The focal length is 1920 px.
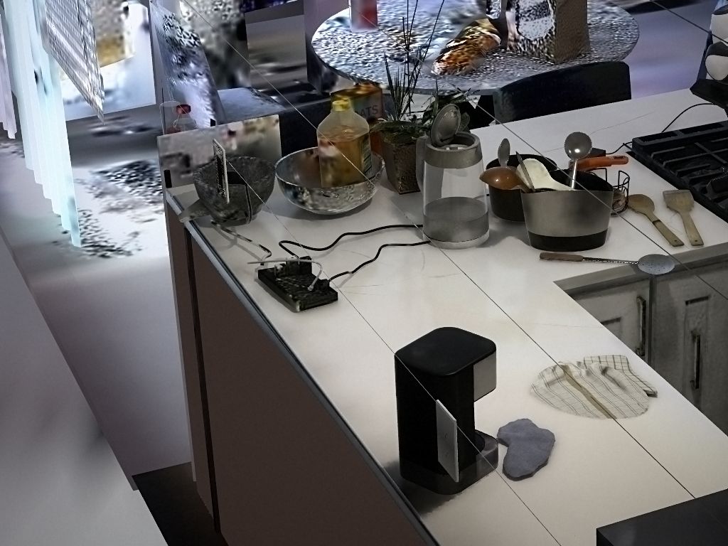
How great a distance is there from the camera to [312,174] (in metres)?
4.808

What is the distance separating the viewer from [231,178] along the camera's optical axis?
4.317 meters

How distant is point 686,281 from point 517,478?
107.0cm

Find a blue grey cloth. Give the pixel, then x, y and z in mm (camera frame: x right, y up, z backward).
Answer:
(522, 461), at (295, -350, -3575)

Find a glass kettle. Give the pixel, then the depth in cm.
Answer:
[447, 215], 443.0 cm

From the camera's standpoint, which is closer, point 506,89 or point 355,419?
point 355,419

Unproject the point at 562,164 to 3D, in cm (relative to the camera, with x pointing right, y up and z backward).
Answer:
(50.5, 27.5, -488.6)

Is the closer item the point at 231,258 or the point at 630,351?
the point at 630,351

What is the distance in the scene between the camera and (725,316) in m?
4.530

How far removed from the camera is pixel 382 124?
183.08 inches

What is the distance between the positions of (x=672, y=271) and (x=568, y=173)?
32.9cm

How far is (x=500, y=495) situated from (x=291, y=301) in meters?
0.894

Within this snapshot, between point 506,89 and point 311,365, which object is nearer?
point 311,365

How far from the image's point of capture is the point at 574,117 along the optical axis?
16.981ft

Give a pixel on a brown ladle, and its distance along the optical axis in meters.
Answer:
(492, 179), 4.300 meters

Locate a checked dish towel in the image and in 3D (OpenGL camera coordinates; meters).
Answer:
(574, 398), at (0.415, -0.247, -3.783)

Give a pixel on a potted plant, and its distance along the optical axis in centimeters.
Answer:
(391, 130), 478.6 centimeters

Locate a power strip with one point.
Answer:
(303, 292)

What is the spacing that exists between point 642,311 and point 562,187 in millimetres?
338

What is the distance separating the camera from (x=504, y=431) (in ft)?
12.071

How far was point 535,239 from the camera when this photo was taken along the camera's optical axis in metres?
4.425

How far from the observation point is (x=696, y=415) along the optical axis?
12.207ft

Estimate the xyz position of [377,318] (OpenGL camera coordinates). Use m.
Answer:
(0.028, -0.099, -4.164)
